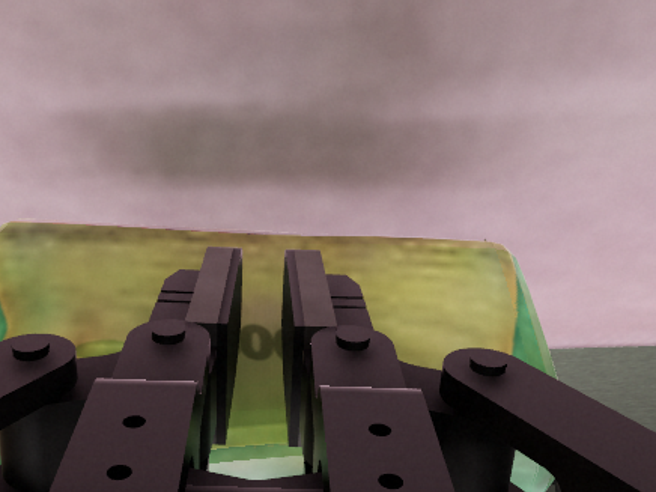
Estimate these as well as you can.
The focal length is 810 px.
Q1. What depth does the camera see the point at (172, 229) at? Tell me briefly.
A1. 18cm from the camera.

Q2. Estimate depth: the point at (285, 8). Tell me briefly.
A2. Roughly 18cm.

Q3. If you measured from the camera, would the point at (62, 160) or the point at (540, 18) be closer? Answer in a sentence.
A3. It's the point at (540, 18).

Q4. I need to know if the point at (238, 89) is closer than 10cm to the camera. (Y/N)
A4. N

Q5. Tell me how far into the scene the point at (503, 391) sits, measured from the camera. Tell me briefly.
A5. Looks like 11cm.

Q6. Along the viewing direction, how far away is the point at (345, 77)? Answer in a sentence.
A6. I'd say 21cm.

